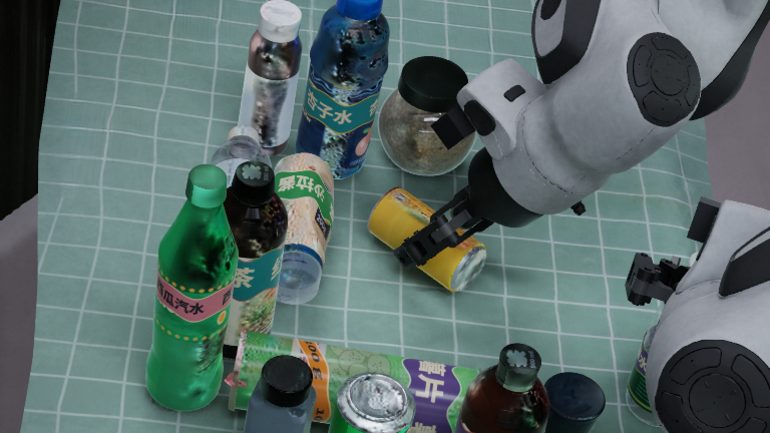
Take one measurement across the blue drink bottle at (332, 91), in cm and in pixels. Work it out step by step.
True size ≈ 6.6 cm
Edge pixels: (306, 86), (377, 100)
Size in the image = √((377 − 306)² + (100 − 86)²) = 72 px
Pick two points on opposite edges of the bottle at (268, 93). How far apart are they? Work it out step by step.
True size ≈ 4.8 cm
Edge pixels: (242, 90), (294, 97)
Size in the image = √((294 − 242)² + (97 − 90)²) = 52 px
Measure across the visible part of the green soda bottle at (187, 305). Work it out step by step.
True size ≈ 5.8 cm
Edge pixels: (154, 302), (229, 310)
Size in the image = √((229 − 154)² + (310 − 302)²) = 75 px
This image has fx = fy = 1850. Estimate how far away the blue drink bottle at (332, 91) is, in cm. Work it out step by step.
Depth = focal length × true size ÷ size in the image = 1850 × 6.6 ÷ 72 = 169.6 cm
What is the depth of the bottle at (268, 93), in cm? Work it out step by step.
Depth = focal length × true size ÷ size in the image = 1850 × 4.8 ÷ 52 = 170.8 cm
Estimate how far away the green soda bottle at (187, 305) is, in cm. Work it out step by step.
Depth = focal length × true size ÷ size in the image = 1850 × 5.8 ÷ 75 = 143.1 cm
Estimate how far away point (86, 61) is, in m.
1.796
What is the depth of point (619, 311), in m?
1.659
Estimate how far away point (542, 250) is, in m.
1.705
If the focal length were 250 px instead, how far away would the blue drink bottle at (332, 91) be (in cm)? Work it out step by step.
Depth = focal length × true size ÷ size in the image = 250 × 6.6 ÷ 72 = 22.9 cm
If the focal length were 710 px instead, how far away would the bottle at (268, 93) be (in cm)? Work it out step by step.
Depth = focal length × true size ÷ size in the image = 710 × 4.8 ÷ 52 = 65.5 cm
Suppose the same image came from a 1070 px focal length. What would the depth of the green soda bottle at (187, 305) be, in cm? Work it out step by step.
Depth = focal length × true size ÷ size in the image = 1070 × 5.8 ÷ 75 = 82.7 cm
